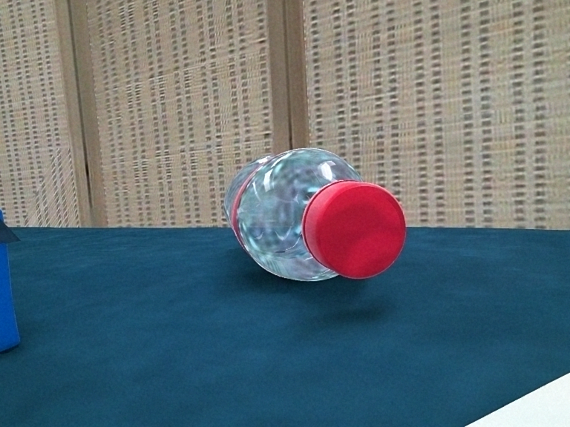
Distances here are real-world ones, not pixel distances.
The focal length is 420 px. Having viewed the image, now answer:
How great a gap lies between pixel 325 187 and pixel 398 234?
0.028m

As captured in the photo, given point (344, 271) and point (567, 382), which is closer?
point (567, 382)

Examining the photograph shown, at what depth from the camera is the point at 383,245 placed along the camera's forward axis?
0.132m

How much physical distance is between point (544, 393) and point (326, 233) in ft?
0.225

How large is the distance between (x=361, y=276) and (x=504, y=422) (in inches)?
2.68

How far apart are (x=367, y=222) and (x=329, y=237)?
0.013 meters

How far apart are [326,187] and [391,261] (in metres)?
0.032

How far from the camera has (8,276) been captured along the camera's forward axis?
0.441ft

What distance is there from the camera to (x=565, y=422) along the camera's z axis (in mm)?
65

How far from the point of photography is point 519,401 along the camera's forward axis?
0.235ft

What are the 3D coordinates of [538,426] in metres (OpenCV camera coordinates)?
(0.039, 0.033, 0.064)

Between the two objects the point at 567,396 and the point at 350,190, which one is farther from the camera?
the point at 350,190

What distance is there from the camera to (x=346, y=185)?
0.130m

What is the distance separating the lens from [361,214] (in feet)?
0.426

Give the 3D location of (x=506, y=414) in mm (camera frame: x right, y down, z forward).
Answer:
(36, 33, 68)

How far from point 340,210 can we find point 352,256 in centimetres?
1.5

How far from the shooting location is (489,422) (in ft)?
0.219

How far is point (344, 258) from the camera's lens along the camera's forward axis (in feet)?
0.426

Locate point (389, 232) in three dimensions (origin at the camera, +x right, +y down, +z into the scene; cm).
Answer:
(3.3, 0.6, 13.2)

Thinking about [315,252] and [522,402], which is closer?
[522,402]

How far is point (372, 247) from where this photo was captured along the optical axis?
0.132 m
